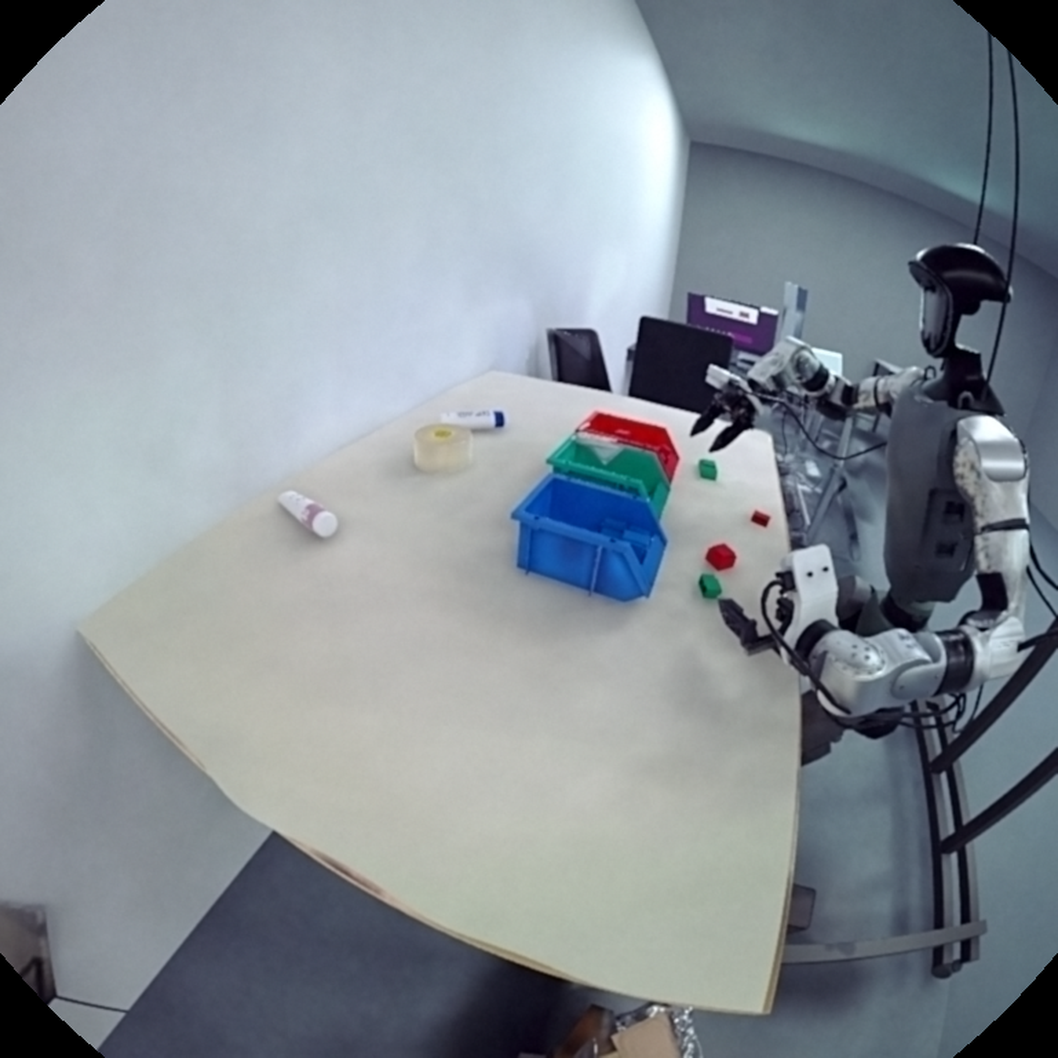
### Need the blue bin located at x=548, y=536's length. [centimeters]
19 cm

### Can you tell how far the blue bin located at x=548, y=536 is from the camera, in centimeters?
53 cm

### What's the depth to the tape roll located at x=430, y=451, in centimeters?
75 cm

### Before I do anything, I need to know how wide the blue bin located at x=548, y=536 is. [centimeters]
13 cm

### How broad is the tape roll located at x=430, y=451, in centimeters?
9 cm

